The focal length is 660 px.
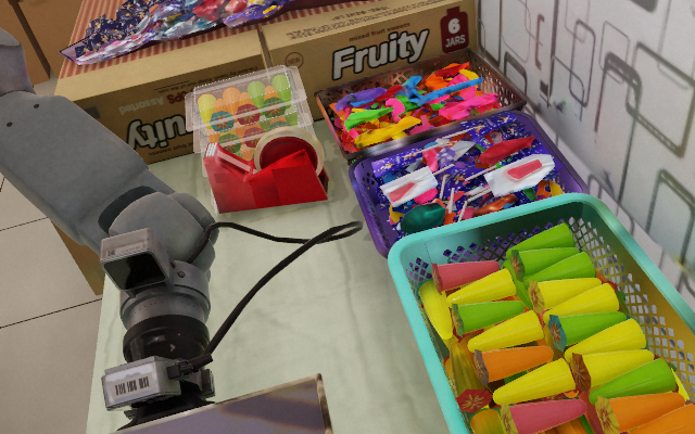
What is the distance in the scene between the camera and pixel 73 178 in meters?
0.615

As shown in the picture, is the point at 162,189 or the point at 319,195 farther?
the point at 319,195

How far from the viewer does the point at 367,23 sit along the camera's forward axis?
998mm

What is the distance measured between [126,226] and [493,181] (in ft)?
1.318

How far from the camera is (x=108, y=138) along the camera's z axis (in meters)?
0.645

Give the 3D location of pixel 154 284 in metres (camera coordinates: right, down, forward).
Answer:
(-0.157, 0.055, 0.538)

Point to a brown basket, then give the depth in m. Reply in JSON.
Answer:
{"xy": [425, 64], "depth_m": 1.030}

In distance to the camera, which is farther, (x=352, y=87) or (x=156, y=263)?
(x=352, y=87)

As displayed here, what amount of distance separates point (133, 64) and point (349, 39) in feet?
1.115

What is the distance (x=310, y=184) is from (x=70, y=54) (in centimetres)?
50.3

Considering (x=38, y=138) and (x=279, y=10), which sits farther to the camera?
(x=279, y=10)

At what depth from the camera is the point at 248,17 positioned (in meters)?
1.042

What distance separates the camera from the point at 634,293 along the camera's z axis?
635 millimetres

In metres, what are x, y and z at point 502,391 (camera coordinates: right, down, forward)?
(0.132, 0.149, 0.565)

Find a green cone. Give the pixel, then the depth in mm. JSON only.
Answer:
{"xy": [630, 381], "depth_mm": 545}

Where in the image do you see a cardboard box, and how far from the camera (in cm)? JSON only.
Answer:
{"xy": [161, 48], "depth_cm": 106.3}

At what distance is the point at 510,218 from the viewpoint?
0.706 m

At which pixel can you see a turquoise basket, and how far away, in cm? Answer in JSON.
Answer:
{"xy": [427, 344], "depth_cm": 59.1}

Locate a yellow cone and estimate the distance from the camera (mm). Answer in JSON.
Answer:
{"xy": [620, 339], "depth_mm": 577}

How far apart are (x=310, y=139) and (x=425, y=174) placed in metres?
0.166

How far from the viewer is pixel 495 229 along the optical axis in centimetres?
70.9

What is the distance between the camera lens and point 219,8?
1055 mm
